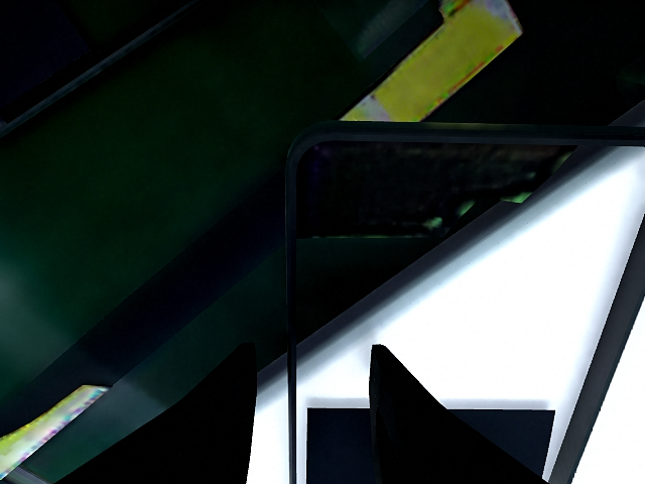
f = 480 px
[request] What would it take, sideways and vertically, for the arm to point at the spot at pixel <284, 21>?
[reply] That's 0.5 inches to the left and 2.8 inches up.
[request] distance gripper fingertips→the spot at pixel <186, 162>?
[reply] I'd put it at 4.7 inches.
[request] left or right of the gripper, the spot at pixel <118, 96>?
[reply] Left!
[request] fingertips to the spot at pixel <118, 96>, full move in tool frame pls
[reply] In the end effector's own frame, reaching the spot at pixel <118, 96> takes a move of 3.1 inches to the left, 1.7 inches up and 4.1 inches forward.
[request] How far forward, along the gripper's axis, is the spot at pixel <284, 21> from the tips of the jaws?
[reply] The spot at pixel <284, 21> is 4.2 inches ahead.
